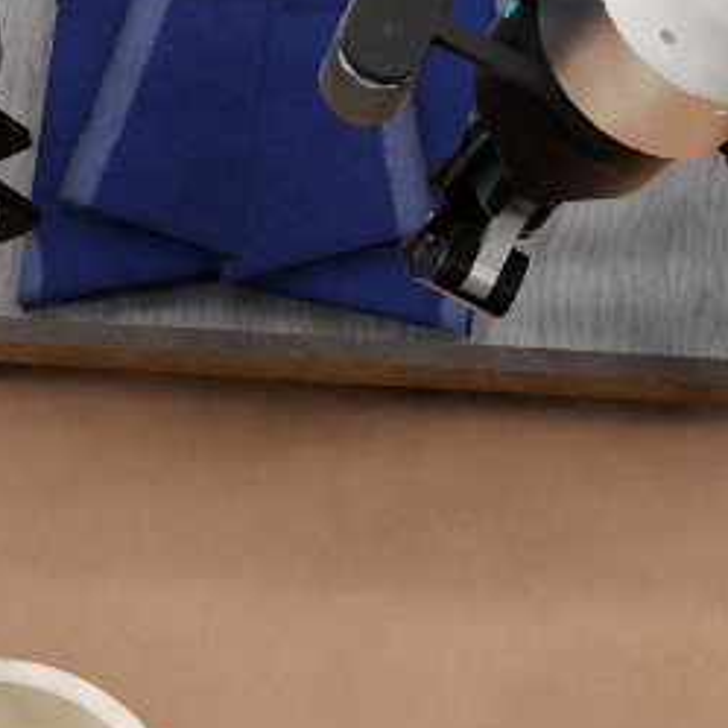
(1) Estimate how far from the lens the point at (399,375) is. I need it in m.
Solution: Roughly 1.41 meters from the viewpoint.
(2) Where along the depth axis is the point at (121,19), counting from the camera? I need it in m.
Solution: Its depth is about 1.40 meters.
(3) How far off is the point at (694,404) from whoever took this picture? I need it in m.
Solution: It's roughly 1.40 meters from the lens.
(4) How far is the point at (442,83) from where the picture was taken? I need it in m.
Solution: I'd say 1.38 meters.
